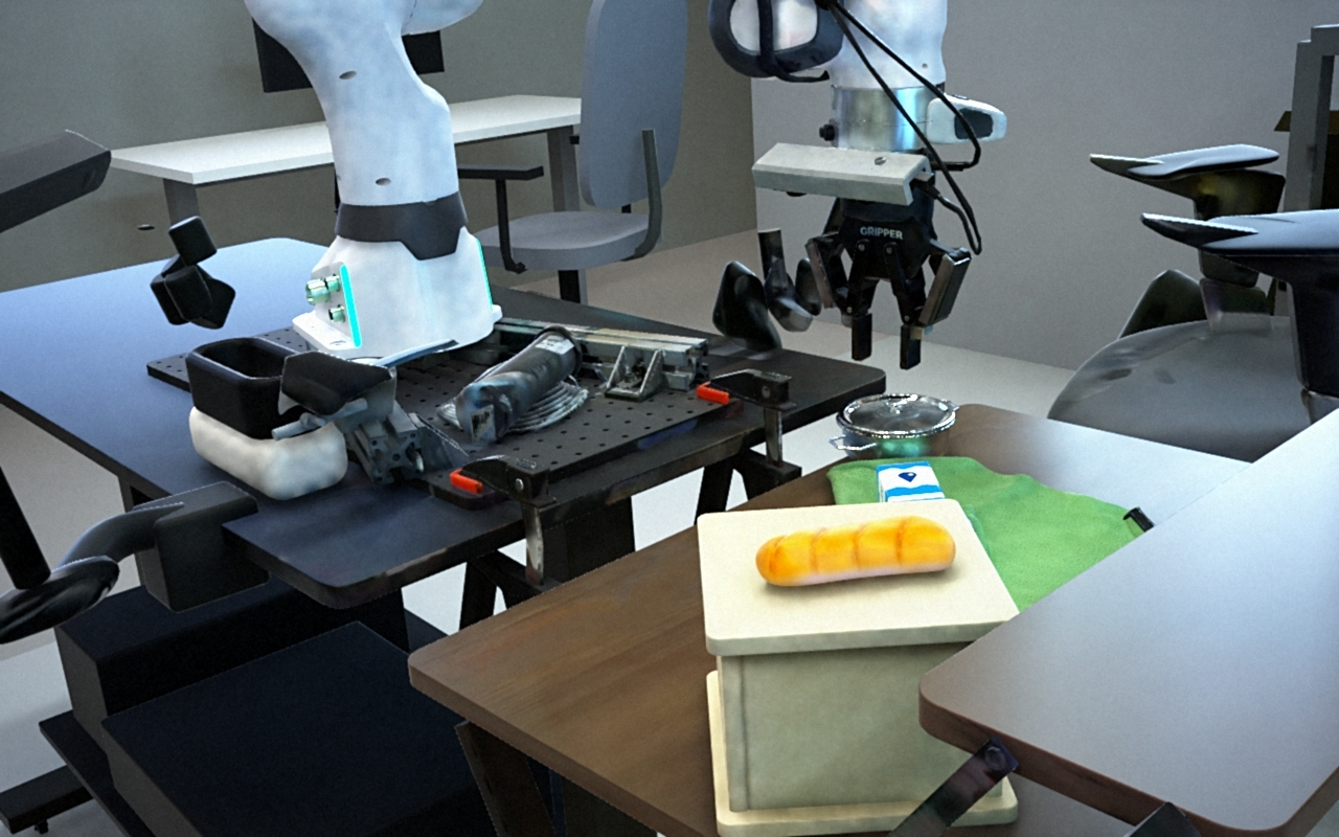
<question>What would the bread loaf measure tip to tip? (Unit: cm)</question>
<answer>10.0 centimetres</answer>
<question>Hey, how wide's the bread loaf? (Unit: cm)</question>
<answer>2.8 centimetres</answer>
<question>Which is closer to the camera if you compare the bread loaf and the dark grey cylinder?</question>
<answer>The bread loaf</answer>
